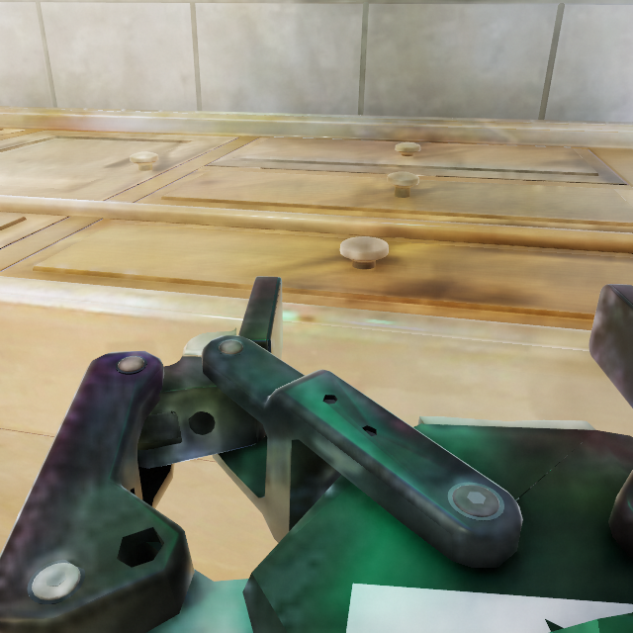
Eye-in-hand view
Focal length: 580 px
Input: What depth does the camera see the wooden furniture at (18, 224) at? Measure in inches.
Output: About 21.0 inches from the camera.
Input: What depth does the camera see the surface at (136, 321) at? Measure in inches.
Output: About 10.5 inches from the camera.
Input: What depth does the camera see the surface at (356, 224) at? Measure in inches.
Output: About 20.0 inches from the camera.
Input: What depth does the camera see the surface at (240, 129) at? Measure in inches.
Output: About 40.2 inches from the camera.
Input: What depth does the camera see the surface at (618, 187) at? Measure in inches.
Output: About 26.5 inches from the camera.
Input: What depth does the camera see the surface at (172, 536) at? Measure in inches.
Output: About 2.8 inches from the camera.
